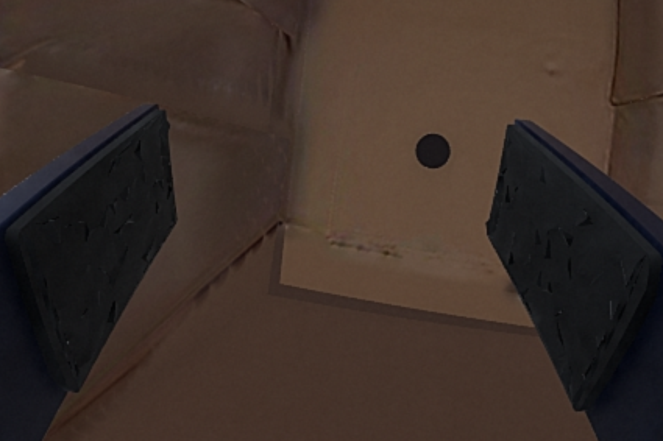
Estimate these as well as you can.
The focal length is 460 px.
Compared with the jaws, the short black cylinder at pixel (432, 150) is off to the right.
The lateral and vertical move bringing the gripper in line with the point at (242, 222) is 2 inches to the left and 5 inches down.
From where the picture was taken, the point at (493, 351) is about 13 inches away.
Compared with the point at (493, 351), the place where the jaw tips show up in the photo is higher.
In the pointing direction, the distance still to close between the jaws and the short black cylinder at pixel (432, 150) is 10 inches.
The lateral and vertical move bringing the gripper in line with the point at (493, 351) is 5 inches to the right and 8 inches down.
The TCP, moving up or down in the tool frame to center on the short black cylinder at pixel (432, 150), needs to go 3 inches down.
